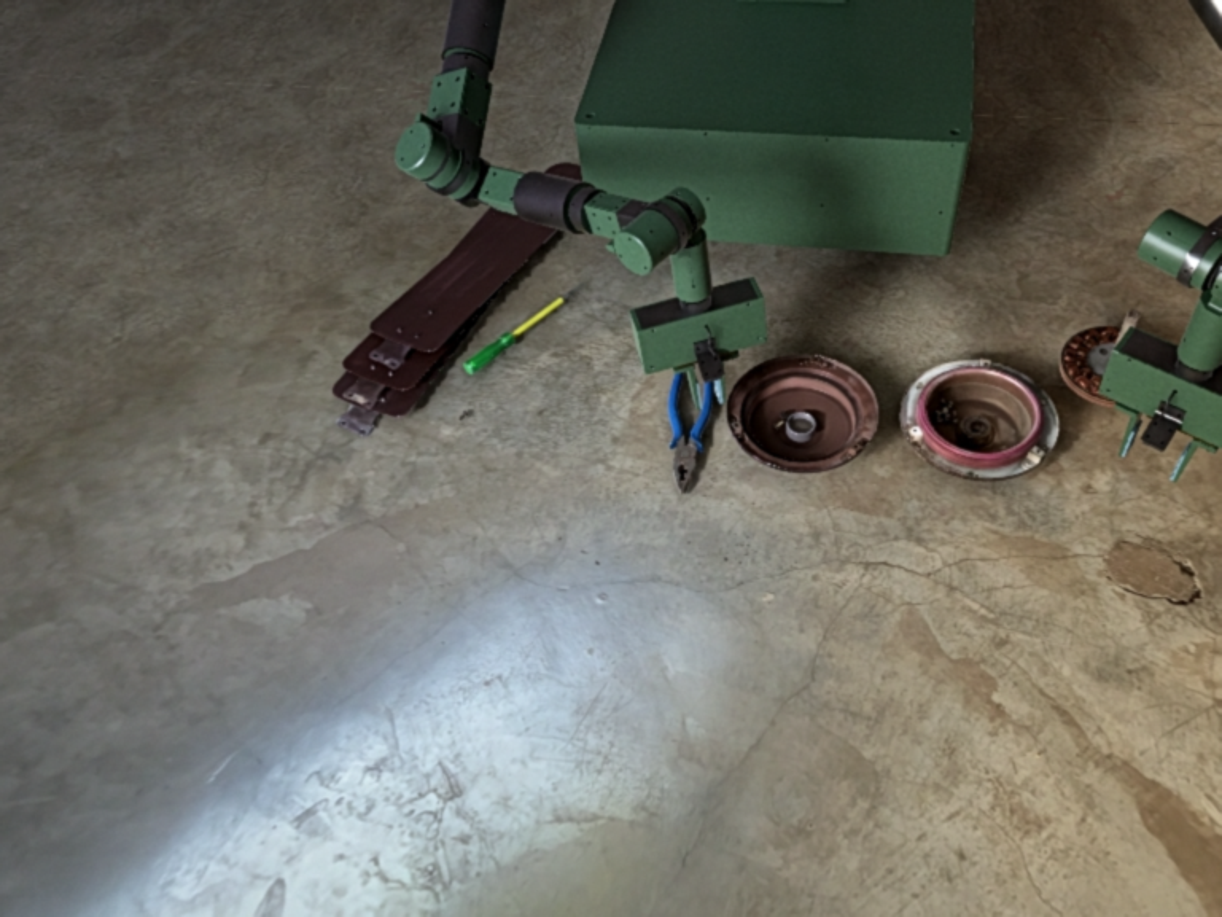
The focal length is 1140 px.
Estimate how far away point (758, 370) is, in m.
1.518
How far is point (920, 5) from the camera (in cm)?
160.6
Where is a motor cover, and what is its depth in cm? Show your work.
Location: (974, 395)
Endpoints: (903, 395), (1054, 445)
Span in pixels = √((1054 - 903)² + (445 - 395)²) = 159 px
Real span ≈ 19.3 cm
Depth = focal length × real span / span in pixels = 1140 × 19.3 / 159 = 138.4 cm
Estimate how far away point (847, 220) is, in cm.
155.2
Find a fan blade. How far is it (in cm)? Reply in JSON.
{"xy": [455, 285], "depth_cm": 168.8}
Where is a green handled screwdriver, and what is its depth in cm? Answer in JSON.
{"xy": [487, 357], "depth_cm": 160.6}
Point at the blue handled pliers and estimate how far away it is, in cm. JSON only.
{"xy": [688, 467], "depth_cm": 146.0}
